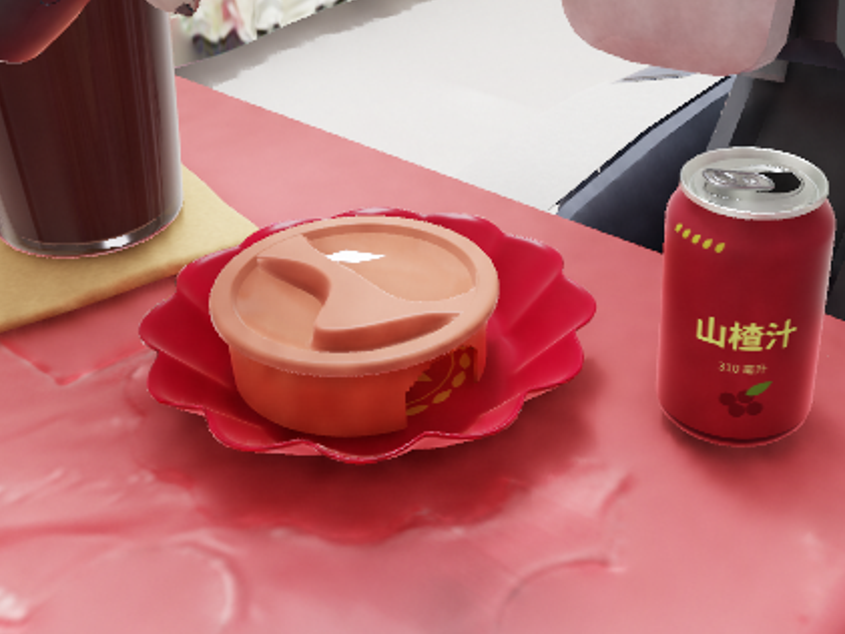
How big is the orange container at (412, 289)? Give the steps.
Real size ≈ 11.2 cm
Edges: (215, 327), (485, 327)
Size in the image = 485 - 215 = 270 px
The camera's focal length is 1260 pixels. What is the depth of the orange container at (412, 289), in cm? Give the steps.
Distance from the camera = focal length × real size / size in the image = 1260 × 11.2 / 270 = 52.3 cm
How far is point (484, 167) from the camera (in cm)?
106.8
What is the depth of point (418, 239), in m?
0.597
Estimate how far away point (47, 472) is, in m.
0.517
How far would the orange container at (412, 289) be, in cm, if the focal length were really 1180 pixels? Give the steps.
Distance from the camera = focal length × real size / size in the image = 1180 × 11.2 / 270 = 48.9 cm
